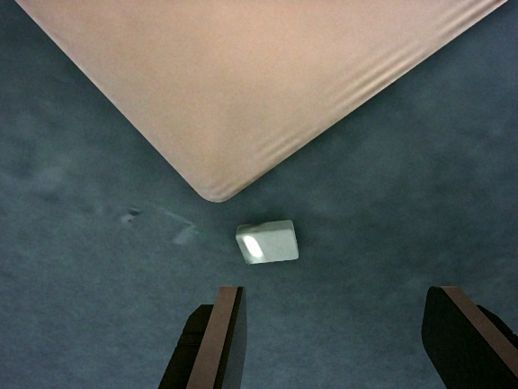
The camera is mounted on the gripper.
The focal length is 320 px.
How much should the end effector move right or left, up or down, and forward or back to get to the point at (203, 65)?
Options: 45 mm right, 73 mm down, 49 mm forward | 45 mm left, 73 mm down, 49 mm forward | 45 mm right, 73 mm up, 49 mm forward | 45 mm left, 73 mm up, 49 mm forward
45 mm left, 73 mm up, 49 mm forward

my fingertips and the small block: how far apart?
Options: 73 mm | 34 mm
73 mm

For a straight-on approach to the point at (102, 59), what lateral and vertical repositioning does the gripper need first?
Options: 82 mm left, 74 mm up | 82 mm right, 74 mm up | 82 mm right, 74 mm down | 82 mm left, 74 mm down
82 mm left, 74 mm up

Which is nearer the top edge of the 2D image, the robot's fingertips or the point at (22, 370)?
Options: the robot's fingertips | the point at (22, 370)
the robot's fingertips

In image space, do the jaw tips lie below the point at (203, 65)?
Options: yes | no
yes

